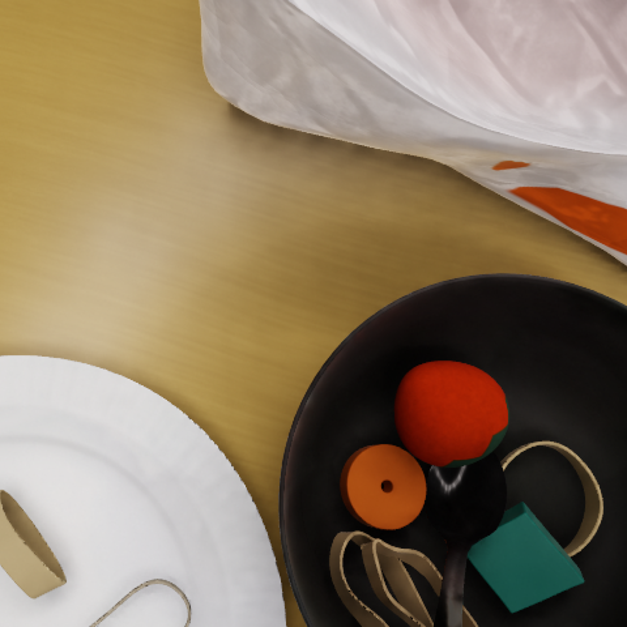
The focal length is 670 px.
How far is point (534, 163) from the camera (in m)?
0.283
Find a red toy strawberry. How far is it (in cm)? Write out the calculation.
Location: (461, 413)
Edges: (394, 414), (509, 414)
Span in the image = 509 - 394 = 115 px
True span ≈ 4.3 cm
Distance = focal length * true span / span in the image = 670 * 4.3 / 115 = 25.1 cm
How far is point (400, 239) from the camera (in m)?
0.328
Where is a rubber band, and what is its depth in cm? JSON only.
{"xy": [421, 558], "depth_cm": 27.5}
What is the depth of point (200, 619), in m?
0.280
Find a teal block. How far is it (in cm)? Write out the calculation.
Location: (532, 579)
Edges: (492, 589), (553, 539)
Span in the image = sqrt((553 - 492)^2 + (589 - 539)^2) = 79 px
True span ≈ 3.1 cm
Distance = focal length * true span / span in the image = 670 * 3.1 / 79 = 26.3 cm
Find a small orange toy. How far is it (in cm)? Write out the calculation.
Location: (400, 464)
Edges: (339, 487), (425, 487)
Span in the image = 425 - 339 = 86 px
True span ≈ 3.6 cm
Distance = focal length * true span / span in the image = 670 * 3.6 / 86 = 28.0 cm
